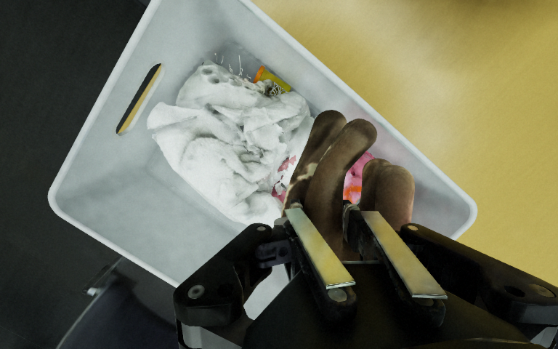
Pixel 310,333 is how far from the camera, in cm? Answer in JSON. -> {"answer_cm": 6.2}
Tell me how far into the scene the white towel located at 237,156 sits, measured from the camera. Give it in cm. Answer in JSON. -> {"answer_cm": 29.9}
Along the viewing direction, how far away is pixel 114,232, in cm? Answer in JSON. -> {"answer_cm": 25.6}
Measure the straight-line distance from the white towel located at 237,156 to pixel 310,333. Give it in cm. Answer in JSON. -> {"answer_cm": 25.5}
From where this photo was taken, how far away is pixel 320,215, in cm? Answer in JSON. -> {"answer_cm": 14.4}
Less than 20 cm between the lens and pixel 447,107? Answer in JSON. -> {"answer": false}
